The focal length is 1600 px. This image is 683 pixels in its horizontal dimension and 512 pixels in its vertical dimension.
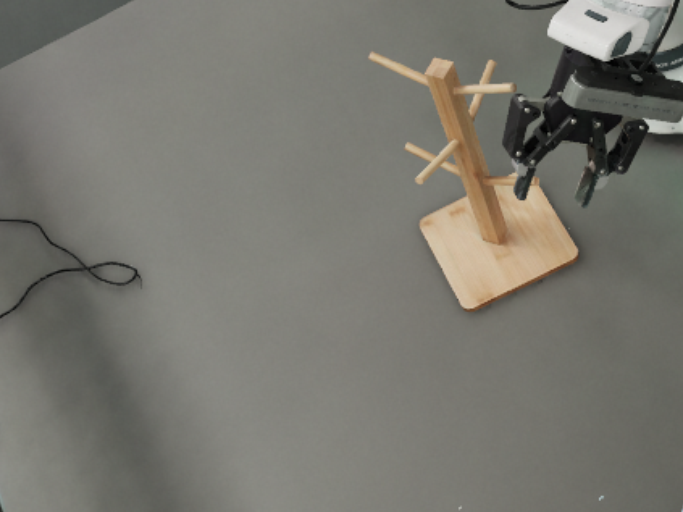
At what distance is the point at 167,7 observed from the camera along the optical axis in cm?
242.1

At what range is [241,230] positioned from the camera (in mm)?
2149

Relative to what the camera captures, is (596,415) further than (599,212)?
No

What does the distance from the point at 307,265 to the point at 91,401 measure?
330 mm

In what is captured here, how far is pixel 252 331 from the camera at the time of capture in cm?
205.4

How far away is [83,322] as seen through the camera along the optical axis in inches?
84.17

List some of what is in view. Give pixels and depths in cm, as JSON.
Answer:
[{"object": "wooden mug rack", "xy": [493, 228], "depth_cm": 198.3}]

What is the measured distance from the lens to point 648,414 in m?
1.842

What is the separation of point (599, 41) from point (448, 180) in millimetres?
662

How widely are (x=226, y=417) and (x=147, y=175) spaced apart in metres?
0.425

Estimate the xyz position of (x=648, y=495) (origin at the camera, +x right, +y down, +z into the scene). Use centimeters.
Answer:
(34.1, 26.5, 179.0)

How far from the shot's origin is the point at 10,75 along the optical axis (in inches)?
95.86

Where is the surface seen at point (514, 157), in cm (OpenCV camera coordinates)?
(16.9, -9.6, 156.9)

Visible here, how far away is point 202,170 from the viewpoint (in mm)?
2225

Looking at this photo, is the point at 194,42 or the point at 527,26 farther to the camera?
the point at 194,42

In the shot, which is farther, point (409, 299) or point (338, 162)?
point (338, 162)

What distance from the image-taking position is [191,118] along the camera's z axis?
2.283 metres

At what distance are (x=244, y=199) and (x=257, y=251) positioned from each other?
0.091 metres
